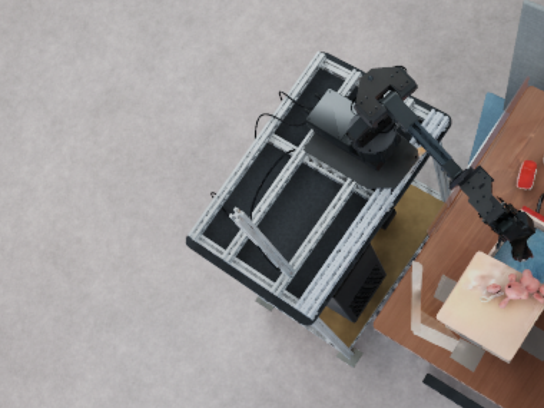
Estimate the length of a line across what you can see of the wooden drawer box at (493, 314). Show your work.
True size ≈ 20.1 cm
Edges: (484, 253), (501, 359)
Size in the image = √((501 − 484)² + (359 − 253)²) = 107 px
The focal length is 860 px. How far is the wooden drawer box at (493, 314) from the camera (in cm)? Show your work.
Distance = focal length × true size / size in the image = 860 × 20.1 / 107 = 161.6 cm
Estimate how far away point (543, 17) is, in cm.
168.9
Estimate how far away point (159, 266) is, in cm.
271.7
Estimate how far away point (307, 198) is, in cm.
189.0
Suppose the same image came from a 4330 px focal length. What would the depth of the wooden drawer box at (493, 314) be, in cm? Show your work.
Distance = focal length × true size / size in the image = 4330 × 20.1 / 107 = 813.4 cm
